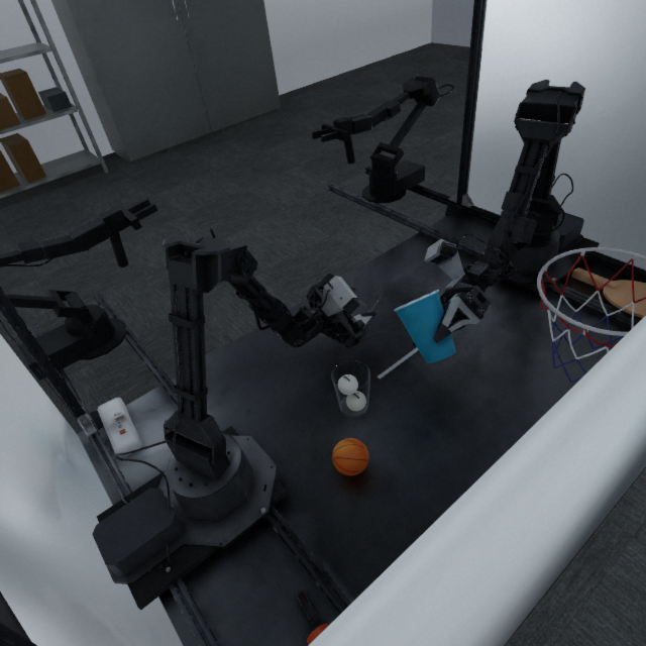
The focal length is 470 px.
- How much distance separates the camera from the small basketball @ (347, 462)? [centimetres]
- Roughly 79.9cm.
- How far do you reckon the point at (230, 390) is from the blue cup @ (419, 321)? [centimetres]
- Roughly 43.7cm.
- Is the point at (309, 401) nearer the camera than the blue cup @ (419, 321) is? (yes/no)
- No.
- In terms of distance to the camera, which is greater: the point at (150, 323) or the point at (230, 390)?
- The point at (150, 323).
